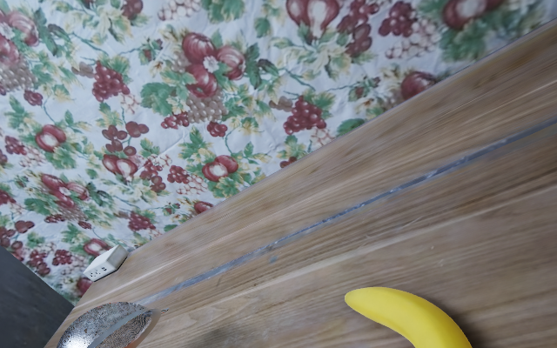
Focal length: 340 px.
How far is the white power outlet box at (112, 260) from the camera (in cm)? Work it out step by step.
True size ≈ 15.8 cm
Edge pixels: (86, 275), (128, 251)
Size in pixels = sqrt((128 - 86)^2 + (275 - 251)^2) = 48 px
Depth = focal length * true size / size in pixels = 340 * 15.8 / 48 = 111.9 cm
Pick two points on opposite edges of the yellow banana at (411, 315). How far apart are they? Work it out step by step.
True size ≈ 3.6 cm
Edge pixels: (400, 334), (422, 298)
Size in pixels = sqrt((422 - 400)^2 + (334 - 298)^2) = 42 px
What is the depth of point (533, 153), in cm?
36.7
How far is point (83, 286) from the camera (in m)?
1.17
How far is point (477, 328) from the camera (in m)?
0.28
